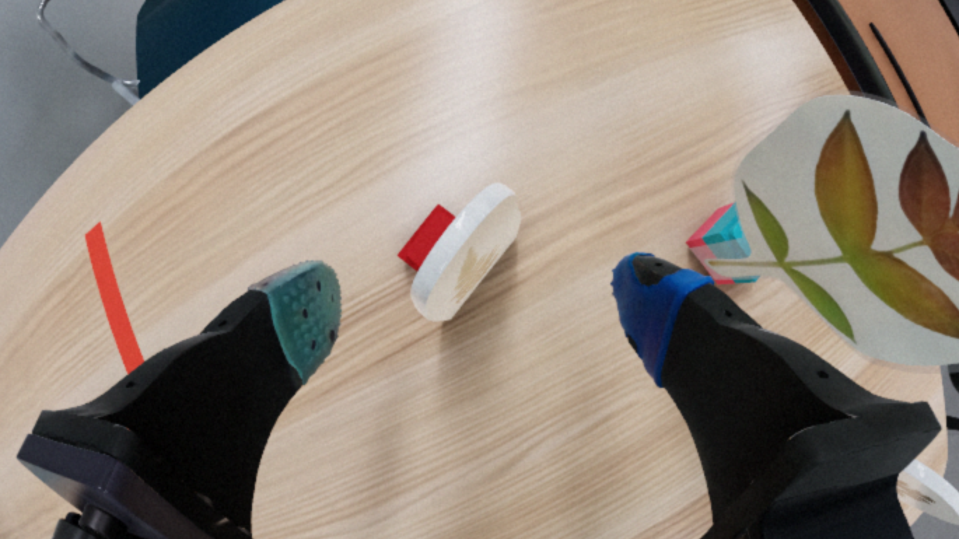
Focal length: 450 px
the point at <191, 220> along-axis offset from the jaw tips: 9.7 centimeters
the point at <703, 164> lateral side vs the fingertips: right
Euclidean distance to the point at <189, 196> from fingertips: 20.9 centimeters
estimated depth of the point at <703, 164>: 23.2 centimeters
